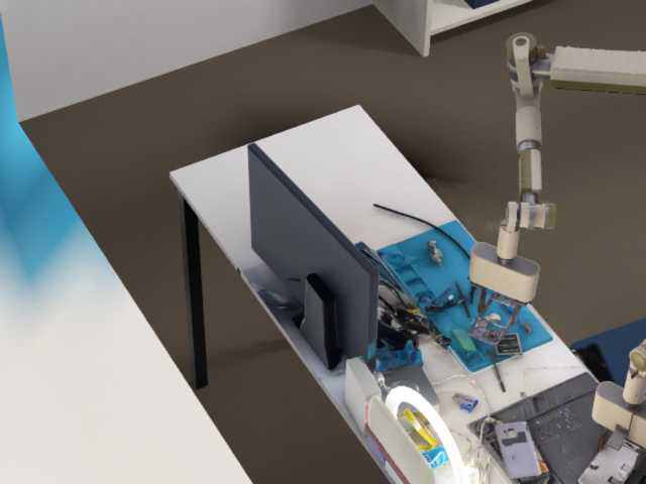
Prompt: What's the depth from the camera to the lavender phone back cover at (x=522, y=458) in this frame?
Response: Around 11.1 ft.

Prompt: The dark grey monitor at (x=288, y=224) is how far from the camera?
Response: Looks like 11.6 ft.

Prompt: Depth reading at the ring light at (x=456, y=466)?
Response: 10.3 ft or so.

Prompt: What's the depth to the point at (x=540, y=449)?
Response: Around 11.2 ft.

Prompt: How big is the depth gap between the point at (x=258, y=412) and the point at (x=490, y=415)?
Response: The point at (x=258, y=412) sits 3.3 ft further back.

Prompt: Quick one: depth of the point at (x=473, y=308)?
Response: I'd say 12.2 ft.

